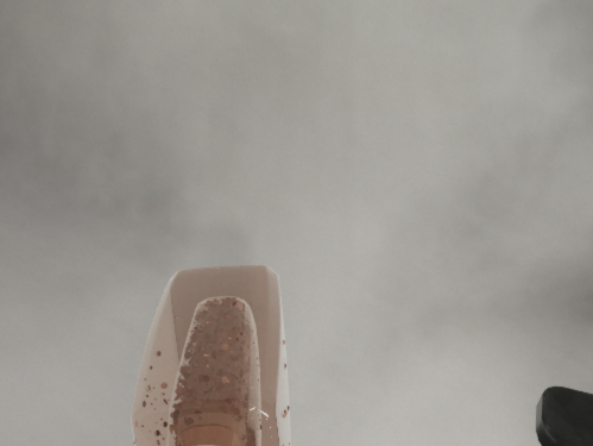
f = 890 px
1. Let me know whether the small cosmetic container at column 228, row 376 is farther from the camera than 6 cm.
Yes
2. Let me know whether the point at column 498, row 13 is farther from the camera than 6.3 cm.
Yes
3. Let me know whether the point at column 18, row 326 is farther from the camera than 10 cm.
Yes
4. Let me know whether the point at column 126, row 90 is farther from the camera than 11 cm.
Yes
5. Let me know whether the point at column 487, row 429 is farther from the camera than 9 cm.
Yes
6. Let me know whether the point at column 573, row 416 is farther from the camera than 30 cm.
No
